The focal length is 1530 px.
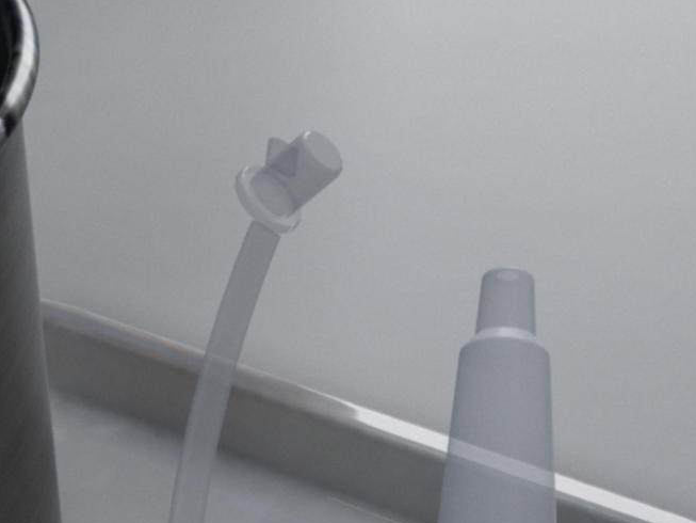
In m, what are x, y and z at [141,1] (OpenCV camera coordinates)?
(-0.059, -0.074, 0.436)

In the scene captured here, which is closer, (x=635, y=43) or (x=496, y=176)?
(x=496, y=176)

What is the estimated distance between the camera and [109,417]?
294mm

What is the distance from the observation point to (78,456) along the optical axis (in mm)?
286

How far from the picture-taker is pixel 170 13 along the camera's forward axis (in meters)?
0.429

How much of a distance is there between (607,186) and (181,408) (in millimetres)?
120

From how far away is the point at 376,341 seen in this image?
314 mm

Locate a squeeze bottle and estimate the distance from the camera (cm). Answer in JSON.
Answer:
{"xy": [306, 169], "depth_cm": 17.0}

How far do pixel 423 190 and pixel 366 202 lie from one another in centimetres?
1.4

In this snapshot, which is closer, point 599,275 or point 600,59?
point 599,275

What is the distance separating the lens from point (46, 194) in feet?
1.187

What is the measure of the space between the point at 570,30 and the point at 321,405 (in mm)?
170

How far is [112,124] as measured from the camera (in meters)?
0.385

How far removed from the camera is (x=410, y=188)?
357 millimetres

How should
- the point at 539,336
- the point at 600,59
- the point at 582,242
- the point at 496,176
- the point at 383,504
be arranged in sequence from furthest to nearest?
the point at 600,59 → the point at 496,176 → the point at 582,242 → the point at 539,336 → the point at 383,504

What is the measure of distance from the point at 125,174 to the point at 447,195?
7.7 cm

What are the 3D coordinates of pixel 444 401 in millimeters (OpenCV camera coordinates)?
(19, 27, 299)

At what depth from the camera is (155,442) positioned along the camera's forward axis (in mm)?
288
